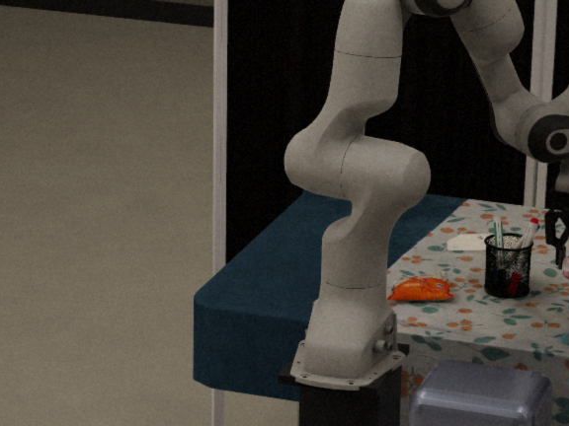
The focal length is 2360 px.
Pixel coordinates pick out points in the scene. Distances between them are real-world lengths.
The spot at pixel <474, 47> lies at a distance from the spot at pixel <408, 367> of about 0.6 metres.
Of the two, the spot at pixel <455, 121> and the black mesh pen cup located at <494, 292>, the one nearest the camera is the black mesh pen cup located at <494, 292>.
From where the picture was taken, the orange snack package located at <413, 290> is about 4.3 metres away.
As far as I can tell, the spot at pixel <474, 47> is 4.0 metres from the camera.
